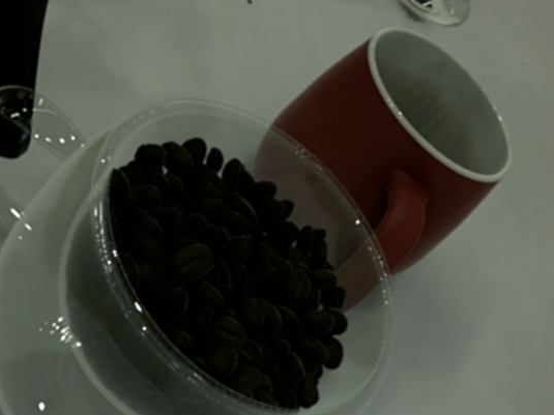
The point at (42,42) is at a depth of 0.37 m.
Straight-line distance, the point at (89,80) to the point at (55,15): 0.04 m.
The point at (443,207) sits 0.34 m from the camera.
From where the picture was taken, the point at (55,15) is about 0.38 m away.
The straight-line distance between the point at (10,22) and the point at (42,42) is 0.16 m.
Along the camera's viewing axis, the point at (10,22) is 0.21 m out.
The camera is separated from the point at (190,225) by 0.21 m.
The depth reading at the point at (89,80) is 0.37 m.
